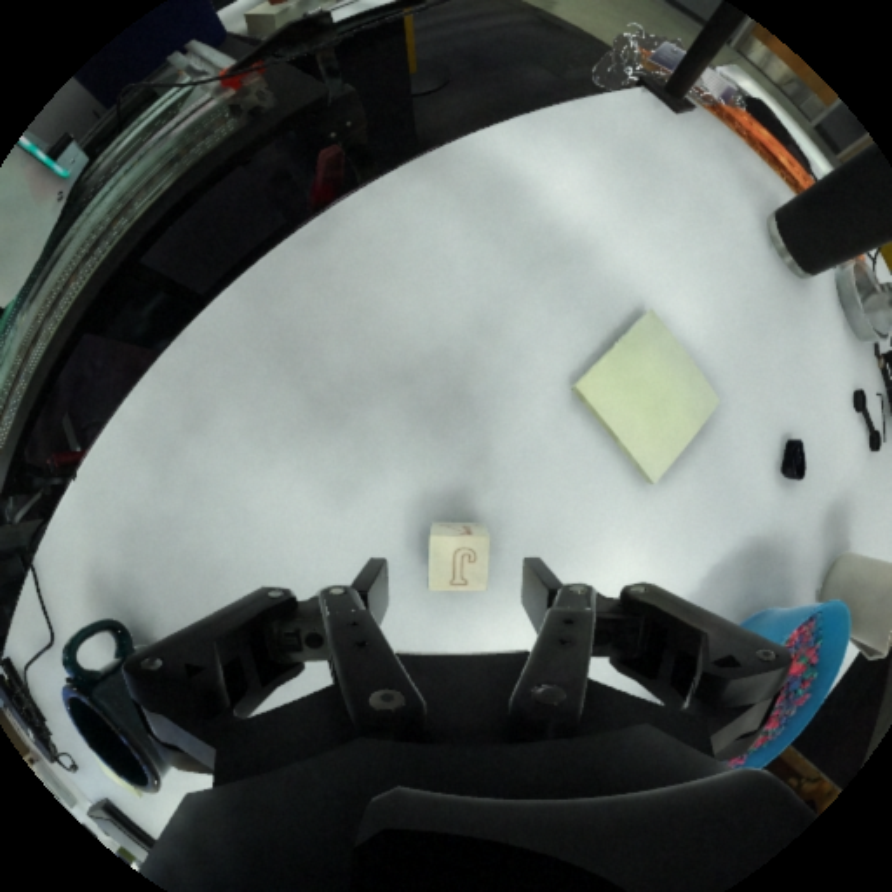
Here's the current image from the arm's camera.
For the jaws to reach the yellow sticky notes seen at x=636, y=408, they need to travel 10.7 centimetres right, 7.7 centimetres up and 4.4 centimetres forward.
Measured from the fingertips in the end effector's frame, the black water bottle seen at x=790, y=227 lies 29.0 centimetres right, 24.2 centimetres up and 2.2 centimetres forward.
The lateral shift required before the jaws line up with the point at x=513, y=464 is 3.4 centimetres right.
